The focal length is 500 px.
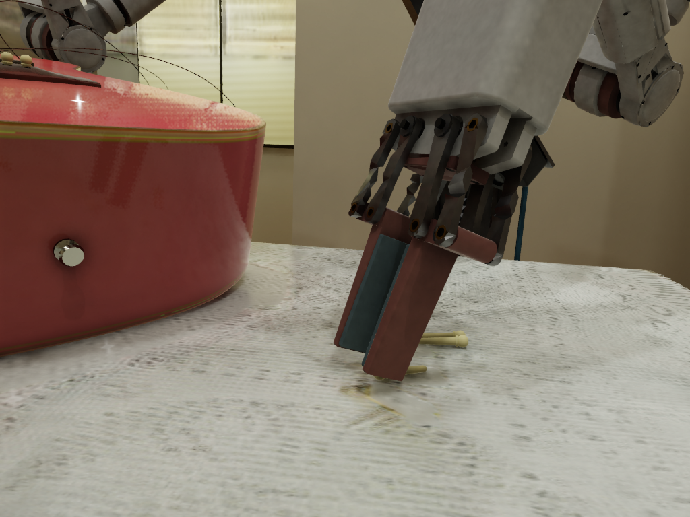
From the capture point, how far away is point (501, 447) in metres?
0.191

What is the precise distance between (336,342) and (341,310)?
0.100 metres

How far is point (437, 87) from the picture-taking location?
21.9cm

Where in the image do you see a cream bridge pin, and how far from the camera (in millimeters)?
[447,341], 287 millimeters

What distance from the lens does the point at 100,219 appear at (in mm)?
261

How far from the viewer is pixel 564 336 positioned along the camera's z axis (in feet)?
1.030

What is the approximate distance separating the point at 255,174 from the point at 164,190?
0.095 meters

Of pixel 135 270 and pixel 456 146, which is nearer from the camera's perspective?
pixel 456 146

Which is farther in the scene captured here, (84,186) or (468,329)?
(468,329)

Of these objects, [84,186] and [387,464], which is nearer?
[387,464]

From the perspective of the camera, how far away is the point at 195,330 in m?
0.300

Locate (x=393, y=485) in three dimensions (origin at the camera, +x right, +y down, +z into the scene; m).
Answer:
(0.016, 0.076, 0.167)

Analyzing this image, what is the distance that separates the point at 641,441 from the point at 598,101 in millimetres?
427

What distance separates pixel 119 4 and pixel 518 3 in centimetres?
72.2

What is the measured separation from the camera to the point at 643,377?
0.844ft

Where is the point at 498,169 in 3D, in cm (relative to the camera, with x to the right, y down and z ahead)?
(6.6, -3.8, 21.4)

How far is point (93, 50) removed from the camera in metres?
0.691

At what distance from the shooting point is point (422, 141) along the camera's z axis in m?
0.234
